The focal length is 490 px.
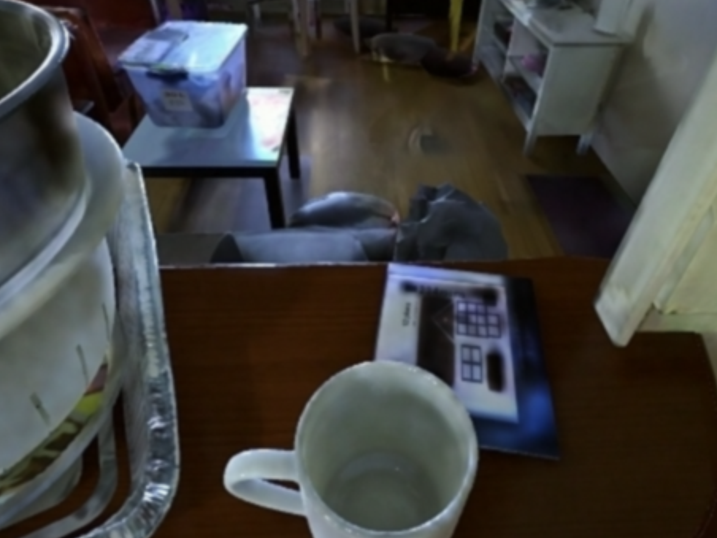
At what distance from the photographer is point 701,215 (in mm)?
283

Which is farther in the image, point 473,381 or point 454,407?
point 473,381

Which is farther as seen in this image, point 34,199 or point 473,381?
point 473,381

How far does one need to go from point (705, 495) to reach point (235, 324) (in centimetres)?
34.1

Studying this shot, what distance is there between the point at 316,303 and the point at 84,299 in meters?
0.184

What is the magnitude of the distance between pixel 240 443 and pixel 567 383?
0.233 m

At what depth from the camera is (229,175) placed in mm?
1683

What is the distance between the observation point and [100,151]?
280 millimetres

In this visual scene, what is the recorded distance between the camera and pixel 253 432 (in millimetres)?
338

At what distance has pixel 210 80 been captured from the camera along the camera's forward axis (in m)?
1.653

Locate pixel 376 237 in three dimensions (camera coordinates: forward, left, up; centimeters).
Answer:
(145.4, -5.9, 10.3)

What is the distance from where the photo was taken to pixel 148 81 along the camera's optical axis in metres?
1.670

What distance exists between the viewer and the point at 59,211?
0.229m

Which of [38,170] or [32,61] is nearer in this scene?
[38,170]

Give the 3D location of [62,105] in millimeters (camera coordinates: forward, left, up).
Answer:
(224, 135, 76)

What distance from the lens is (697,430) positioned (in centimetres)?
33.5

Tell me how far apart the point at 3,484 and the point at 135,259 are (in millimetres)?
150
